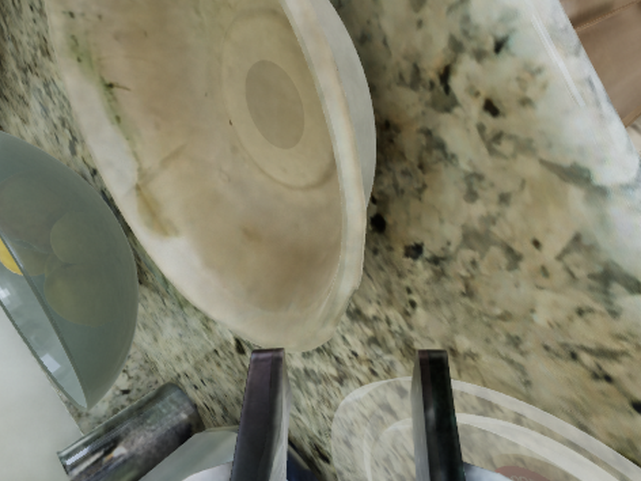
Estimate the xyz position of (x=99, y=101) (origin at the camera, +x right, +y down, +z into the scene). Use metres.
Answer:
(-0.117, -0.074, 0.274)

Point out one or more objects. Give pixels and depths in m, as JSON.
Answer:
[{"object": "fruit bowl", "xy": [71, 238], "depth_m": 0.394}, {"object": "beige bowl", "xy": [223, 109], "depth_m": 0.279}]

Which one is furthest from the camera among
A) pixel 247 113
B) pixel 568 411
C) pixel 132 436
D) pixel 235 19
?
pixel 132 436

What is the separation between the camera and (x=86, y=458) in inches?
21.26

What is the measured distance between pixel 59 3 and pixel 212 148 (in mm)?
98

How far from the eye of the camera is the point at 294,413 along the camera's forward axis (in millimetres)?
401

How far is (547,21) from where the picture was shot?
0.15 m

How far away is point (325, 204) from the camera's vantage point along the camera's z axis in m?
0.25

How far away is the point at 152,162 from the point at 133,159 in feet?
0.03

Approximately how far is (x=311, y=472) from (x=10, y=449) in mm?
396

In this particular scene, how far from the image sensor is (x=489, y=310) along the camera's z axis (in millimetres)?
205

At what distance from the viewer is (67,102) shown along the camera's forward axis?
45.3 cm

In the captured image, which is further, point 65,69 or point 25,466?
point 25,466

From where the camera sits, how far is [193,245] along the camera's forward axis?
0.941 ft

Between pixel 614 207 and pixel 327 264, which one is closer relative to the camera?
pixel 614 207

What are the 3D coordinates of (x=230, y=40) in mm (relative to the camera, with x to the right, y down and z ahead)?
(-43, -97, 245)

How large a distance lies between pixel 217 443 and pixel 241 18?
34.9 cm

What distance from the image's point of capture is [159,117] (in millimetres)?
287
